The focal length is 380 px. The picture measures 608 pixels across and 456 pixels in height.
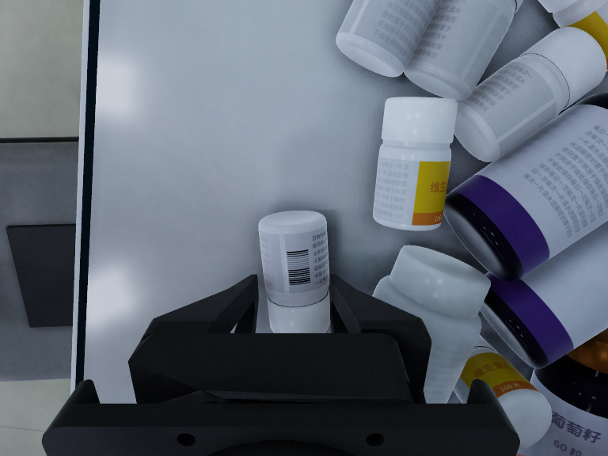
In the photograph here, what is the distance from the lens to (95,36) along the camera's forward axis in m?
0.157

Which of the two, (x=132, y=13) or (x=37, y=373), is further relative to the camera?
(x=37, y=373)

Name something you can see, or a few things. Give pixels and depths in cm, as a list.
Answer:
- small white bottle [536, 101]: 14.8 cm

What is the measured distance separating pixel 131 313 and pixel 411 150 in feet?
0.507

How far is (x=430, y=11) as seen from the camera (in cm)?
14.1

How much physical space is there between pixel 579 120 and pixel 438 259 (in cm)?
7.7

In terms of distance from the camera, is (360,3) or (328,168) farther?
(328,168)

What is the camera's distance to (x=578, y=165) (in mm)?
143

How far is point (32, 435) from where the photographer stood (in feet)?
3.339

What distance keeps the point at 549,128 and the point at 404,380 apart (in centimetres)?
12.9

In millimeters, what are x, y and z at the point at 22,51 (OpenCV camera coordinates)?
(-567, -355, 768)

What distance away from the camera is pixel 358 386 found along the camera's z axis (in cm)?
8.8

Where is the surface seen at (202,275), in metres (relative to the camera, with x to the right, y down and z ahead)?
(-0.051, 0.023, 0.189)

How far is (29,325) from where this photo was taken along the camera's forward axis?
714 mm

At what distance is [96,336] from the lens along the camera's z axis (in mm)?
194

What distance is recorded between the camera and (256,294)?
180 millimetres

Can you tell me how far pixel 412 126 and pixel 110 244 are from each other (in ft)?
0.480

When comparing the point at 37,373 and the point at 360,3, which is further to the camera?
the point at 37,373
